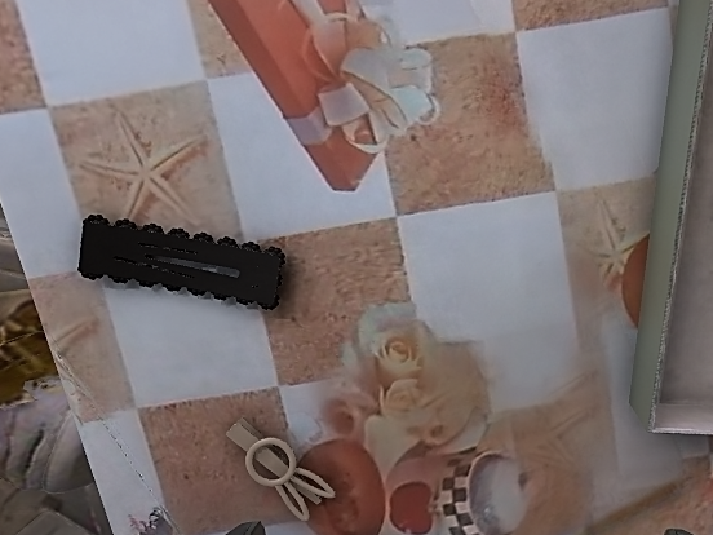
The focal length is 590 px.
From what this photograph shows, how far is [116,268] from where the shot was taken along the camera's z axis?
27.0 cm

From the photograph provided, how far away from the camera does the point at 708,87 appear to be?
0.722 feet

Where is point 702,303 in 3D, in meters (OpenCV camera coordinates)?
(0.152, 0.016, 0.234)

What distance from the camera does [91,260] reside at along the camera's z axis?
0.27m

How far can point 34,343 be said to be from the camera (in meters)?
0.66

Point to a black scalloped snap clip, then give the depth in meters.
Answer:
(96, 262), 0.270 meters

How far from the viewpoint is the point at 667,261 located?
8.47 inches

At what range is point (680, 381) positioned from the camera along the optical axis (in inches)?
9.48

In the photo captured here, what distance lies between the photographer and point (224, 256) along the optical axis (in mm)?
265

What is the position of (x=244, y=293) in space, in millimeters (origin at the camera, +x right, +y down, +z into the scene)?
(-45, 12, 263)

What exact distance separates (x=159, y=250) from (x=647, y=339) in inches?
8.31

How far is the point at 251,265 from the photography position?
0.858 ft
